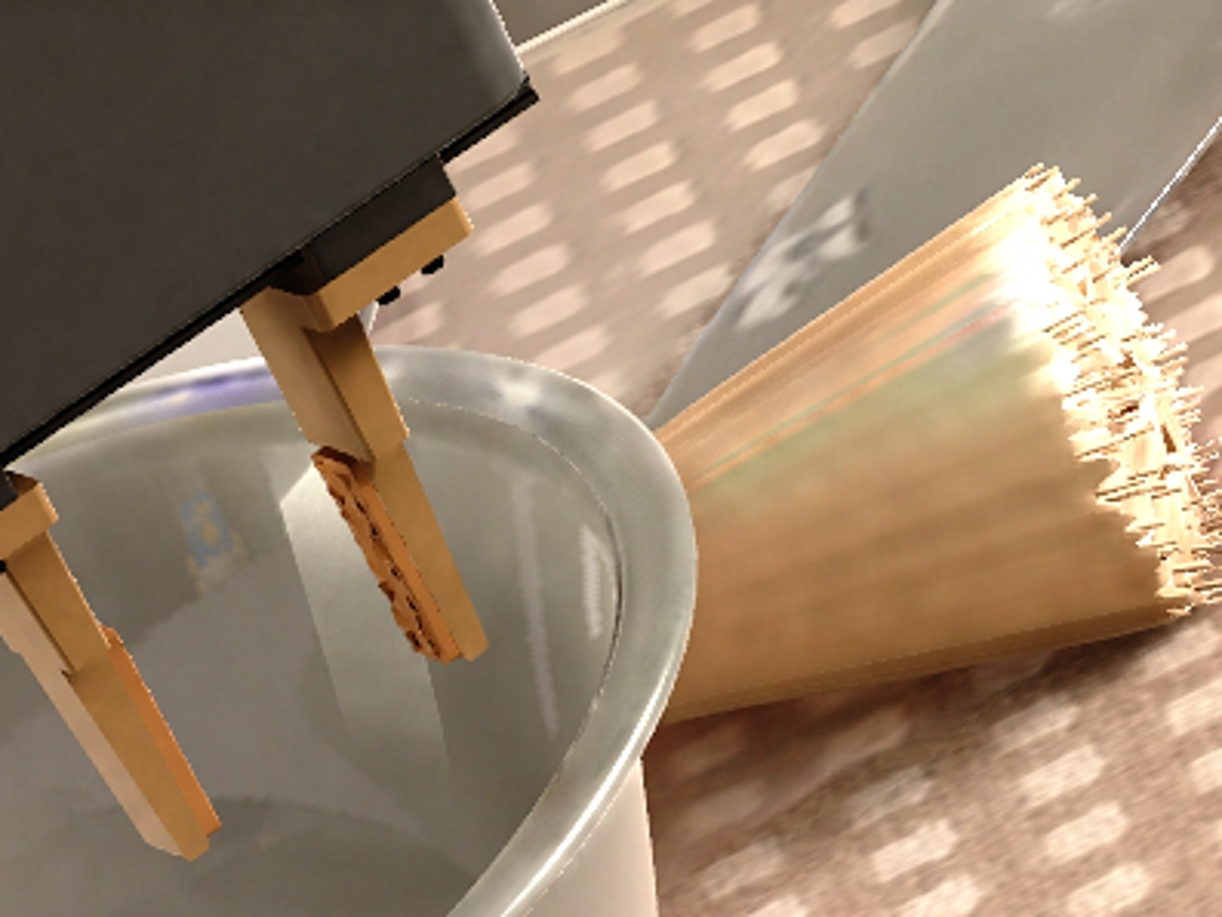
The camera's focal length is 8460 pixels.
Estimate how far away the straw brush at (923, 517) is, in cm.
131.8
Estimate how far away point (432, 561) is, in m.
1.215
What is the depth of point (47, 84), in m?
1.155
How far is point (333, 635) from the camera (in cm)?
133.8
